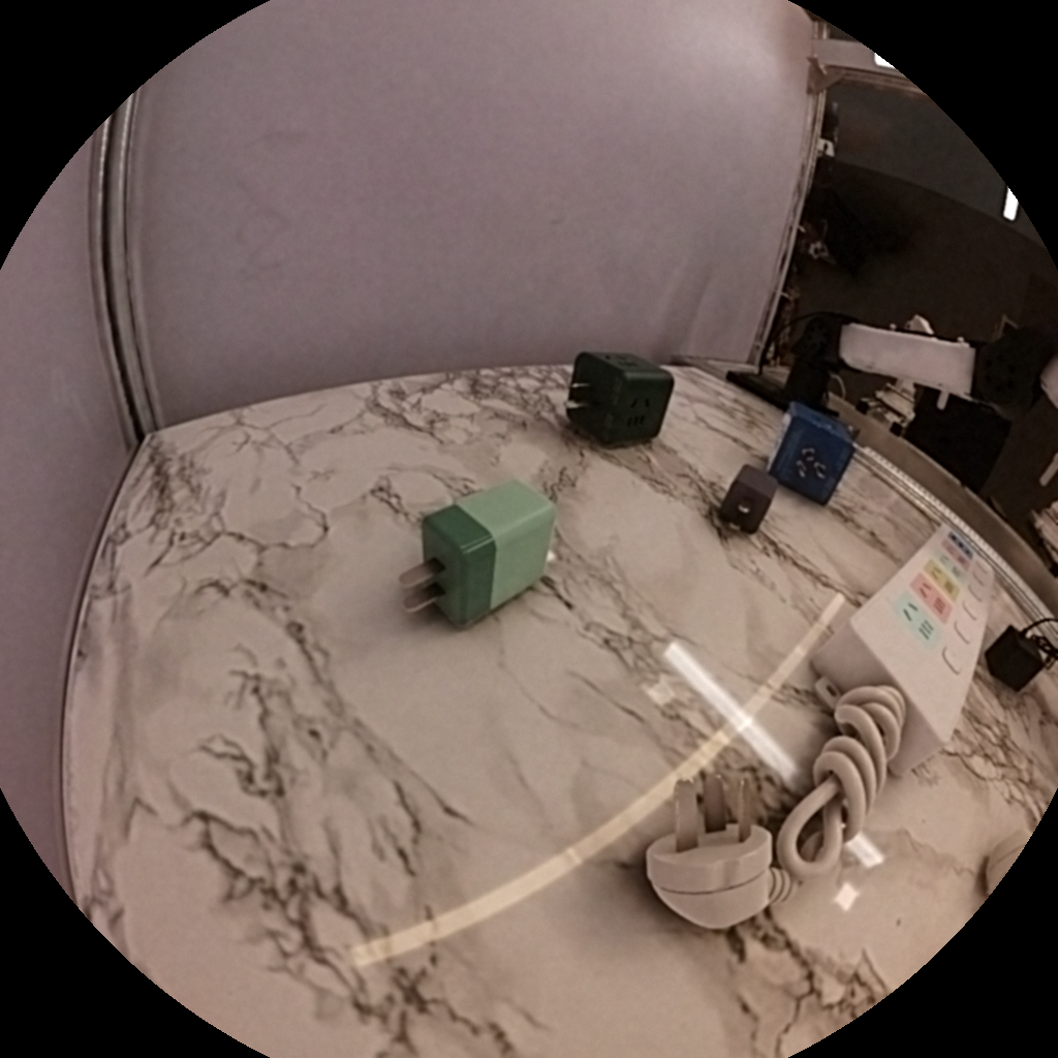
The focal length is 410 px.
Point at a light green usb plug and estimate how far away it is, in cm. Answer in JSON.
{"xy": [492, 551], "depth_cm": 13.2}
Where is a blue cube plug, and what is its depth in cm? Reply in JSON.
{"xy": [819, 445], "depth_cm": 25.5}
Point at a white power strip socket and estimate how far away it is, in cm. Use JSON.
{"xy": [897, 661], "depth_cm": 11.6}
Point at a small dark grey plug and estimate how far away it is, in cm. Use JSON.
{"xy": [747, 500], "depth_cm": 21.4}
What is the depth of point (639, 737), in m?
0.12
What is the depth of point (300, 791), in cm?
9.1
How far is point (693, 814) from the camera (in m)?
0.08
